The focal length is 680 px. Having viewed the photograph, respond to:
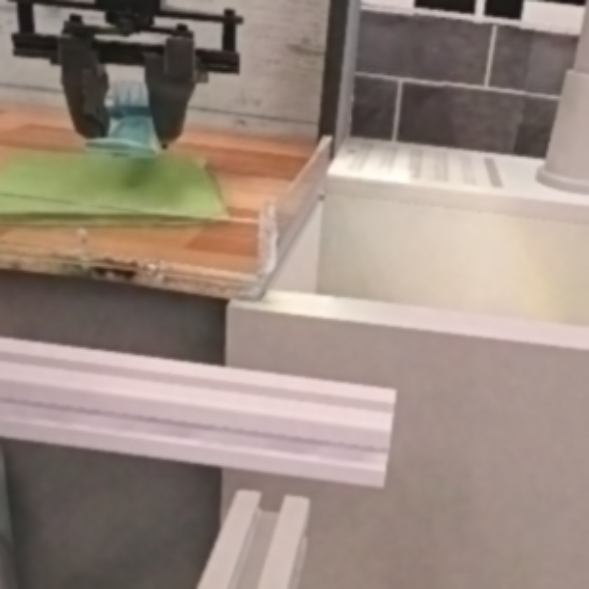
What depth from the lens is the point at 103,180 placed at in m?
0.348

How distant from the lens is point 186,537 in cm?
34.6

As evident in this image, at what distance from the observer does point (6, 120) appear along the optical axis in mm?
473

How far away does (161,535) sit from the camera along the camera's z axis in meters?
0.349

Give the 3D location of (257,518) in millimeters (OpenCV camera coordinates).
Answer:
(-8, 57, 188)

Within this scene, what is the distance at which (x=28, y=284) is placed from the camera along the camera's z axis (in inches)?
12.01

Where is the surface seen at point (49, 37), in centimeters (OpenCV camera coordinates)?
(-10.5, -11.5, 31.4)

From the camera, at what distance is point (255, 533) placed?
184mm

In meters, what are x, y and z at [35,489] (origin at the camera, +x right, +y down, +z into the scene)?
(-0.115, 0.088, 0.350)

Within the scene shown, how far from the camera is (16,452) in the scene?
0.343 m

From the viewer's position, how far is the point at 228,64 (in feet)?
1.076

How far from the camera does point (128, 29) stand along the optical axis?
31.0 centimetres
